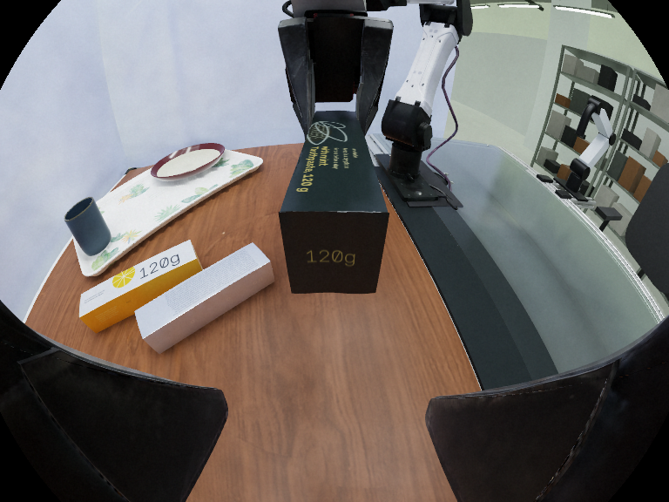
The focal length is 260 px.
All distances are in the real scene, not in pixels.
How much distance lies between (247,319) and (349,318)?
0.113 meters

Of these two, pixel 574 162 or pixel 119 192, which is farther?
pixel 574 162

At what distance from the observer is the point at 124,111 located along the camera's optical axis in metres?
0.509

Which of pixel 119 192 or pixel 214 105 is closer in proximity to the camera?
pixel 119 192

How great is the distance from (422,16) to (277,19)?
368 millimetres

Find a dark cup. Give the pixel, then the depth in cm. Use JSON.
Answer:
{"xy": [97, 238], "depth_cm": 31.0}

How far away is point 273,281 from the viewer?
303mm

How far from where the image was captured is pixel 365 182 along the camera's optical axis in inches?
4.04

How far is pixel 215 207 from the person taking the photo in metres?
0.423

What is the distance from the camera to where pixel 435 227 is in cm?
38.4

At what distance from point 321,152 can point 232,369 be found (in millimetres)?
215

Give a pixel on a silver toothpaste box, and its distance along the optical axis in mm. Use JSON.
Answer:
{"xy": [165, 311], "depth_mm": 222}

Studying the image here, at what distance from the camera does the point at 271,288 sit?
0.299m

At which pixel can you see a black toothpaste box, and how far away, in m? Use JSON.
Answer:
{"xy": [328, 238], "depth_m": 0.095}

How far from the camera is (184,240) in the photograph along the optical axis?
359 millimetres

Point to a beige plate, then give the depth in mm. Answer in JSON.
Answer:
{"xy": [194, 160], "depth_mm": 573}

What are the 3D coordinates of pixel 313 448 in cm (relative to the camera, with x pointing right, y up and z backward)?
(-1.8, -16.7, -17.1)

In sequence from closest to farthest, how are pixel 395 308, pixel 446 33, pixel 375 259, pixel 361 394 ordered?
pixel 375 259
pixel 361 394
pixel 395 308
pixel 446 33

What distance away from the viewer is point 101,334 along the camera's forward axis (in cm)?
22.4

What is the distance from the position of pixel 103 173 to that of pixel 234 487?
0.801 metres

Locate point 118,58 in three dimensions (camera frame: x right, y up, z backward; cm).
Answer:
(-62.4, 55.4, -39.2)
